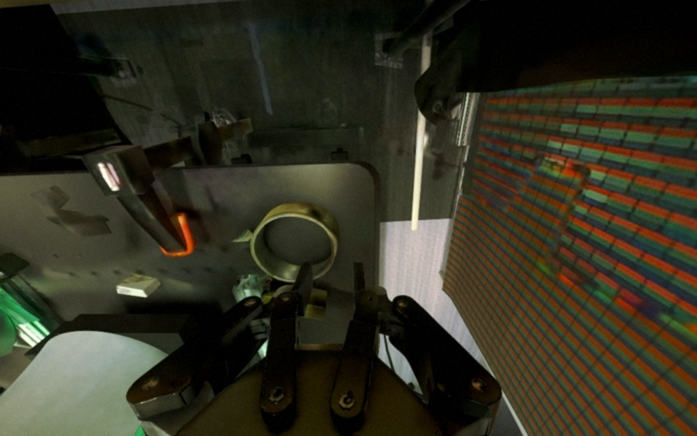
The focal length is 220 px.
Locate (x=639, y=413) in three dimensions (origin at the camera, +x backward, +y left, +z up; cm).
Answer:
(-41.3, -53.5, -36.0)

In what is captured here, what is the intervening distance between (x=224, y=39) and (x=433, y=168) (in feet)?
3.227

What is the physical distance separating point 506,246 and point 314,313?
72.6cm

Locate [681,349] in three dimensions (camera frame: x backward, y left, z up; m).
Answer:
(-0.354, -0.524, -0.207)

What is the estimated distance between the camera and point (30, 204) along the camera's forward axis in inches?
8.51

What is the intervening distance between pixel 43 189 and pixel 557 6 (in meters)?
0.793

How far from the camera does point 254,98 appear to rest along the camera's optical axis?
0.916 metres

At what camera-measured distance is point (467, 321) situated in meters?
1.009

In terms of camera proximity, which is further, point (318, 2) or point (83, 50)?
point (83, 50)

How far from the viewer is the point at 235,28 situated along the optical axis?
81.0 cm

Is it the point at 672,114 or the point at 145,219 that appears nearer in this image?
the point at 145,219

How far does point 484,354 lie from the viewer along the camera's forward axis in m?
0.900

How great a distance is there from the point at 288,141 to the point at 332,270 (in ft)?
2.533

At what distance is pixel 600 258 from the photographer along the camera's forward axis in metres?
0.459

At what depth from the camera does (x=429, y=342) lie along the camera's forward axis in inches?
3.92

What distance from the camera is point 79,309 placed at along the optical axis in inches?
11.28

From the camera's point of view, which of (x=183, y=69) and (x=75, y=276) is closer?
(x=75, y=276)
